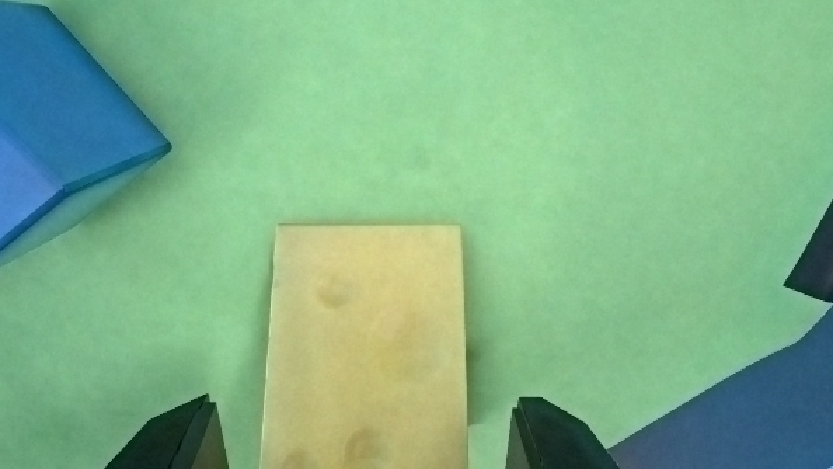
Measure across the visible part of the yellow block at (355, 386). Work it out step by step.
Physical span ~ 3.6 cm
Edges: (265, 386), (466, 386)
Apparent span = 466 - 265 = 201 px
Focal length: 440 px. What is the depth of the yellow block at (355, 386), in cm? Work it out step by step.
Depth = focal length * physical span / apparent span = 440 * 3.6 / 201 = 7.9 cm
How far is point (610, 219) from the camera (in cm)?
8.8
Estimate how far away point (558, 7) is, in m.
0.07
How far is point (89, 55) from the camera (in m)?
0.07
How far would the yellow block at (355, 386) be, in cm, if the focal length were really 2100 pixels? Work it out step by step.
Depth = focal length * physical span / apparent span = 2100 * 3.6 / 201 = 37.6 cm
